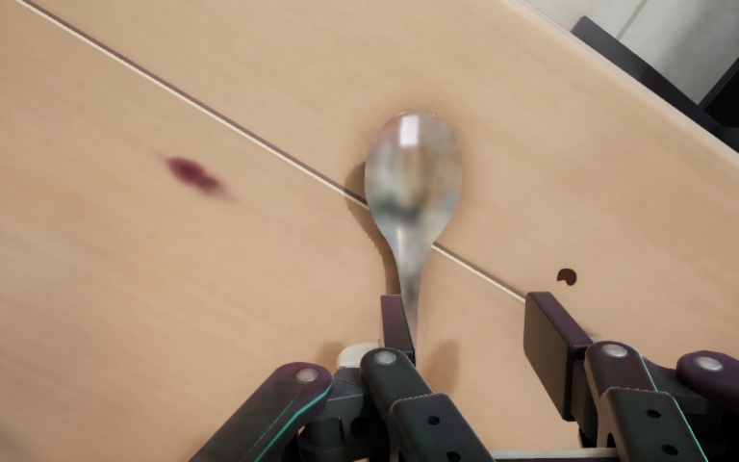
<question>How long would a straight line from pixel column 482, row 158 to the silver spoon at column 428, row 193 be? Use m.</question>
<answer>0.023</answer>
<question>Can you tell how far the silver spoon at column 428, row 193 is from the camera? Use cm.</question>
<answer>18.9</answer>
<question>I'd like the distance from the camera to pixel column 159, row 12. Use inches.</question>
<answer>6.8</answer>
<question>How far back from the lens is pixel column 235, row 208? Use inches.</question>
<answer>7.6</answer>
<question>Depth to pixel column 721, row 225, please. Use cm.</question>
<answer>19.9</answer>
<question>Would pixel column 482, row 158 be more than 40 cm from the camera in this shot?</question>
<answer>no</answer>
